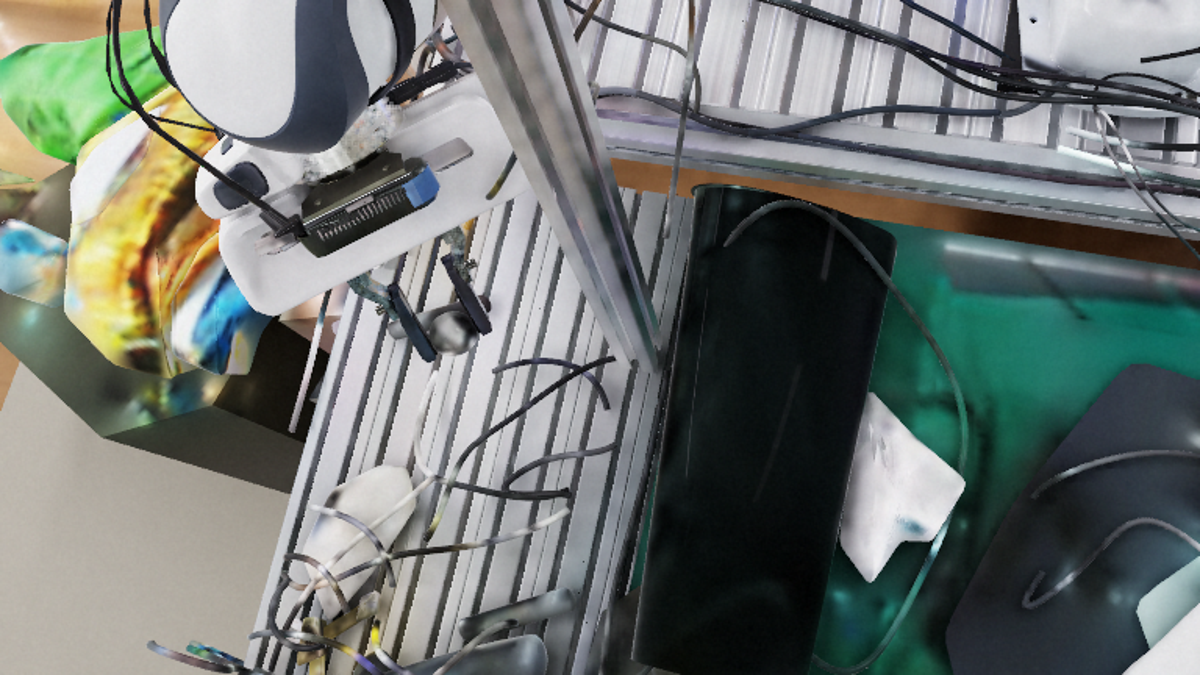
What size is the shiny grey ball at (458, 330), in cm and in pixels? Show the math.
Real size ≈ 3.3 cm
Edges: (431, 344), (473, 323)
Apparent size = √((473 - 431)² + (344 - 323)²) = 47 px
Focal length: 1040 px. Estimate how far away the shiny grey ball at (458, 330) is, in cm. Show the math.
Distance from the camera = focal length × real size / apparent size = 1040 × 3.3 / 47 = 73.0 cm
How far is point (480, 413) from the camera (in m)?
0.833
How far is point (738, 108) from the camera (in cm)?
83.4
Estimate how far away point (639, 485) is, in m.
0.786
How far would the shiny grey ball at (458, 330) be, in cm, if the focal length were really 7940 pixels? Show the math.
Distance from the camera = focal length × real size / apparent size = 7940 × 3.3 / 47 = 557.5 cm
